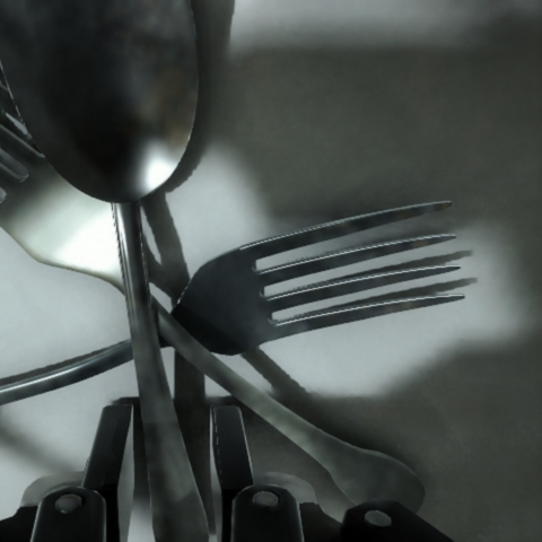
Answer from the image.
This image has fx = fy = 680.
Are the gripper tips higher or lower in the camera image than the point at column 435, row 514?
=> Higher.
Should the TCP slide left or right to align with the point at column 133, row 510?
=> Left.
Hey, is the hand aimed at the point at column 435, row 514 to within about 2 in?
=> Nope.
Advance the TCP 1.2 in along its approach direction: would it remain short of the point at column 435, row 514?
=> Nope.
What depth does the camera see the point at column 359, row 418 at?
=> 7 in.
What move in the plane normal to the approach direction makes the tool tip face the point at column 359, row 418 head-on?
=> Right 2 in; up 0 in.
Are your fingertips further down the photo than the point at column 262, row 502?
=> Nope.
